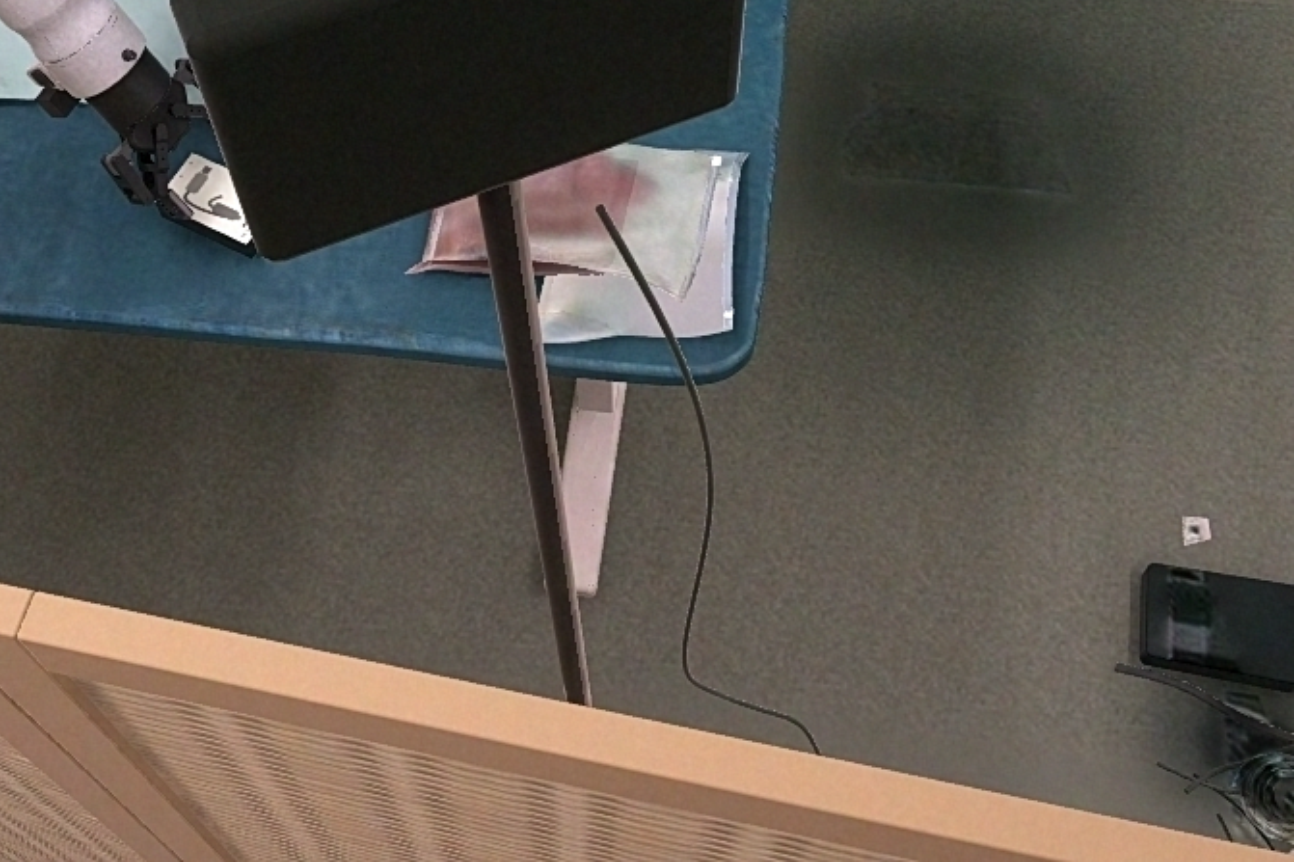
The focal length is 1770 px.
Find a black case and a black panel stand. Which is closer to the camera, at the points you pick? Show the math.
Black case: pixel (1250, 635), depth ≈ 226.3 cm
Black panel stand: pixel (438, 112), depth ≈ 69.6 cm
Comparison: 69.6 < 226.3
Closer to the camera: black panel stand
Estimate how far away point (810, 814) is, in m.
0.545
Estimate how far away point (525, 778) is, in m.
0.607
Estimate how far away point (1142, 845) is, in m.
0.529
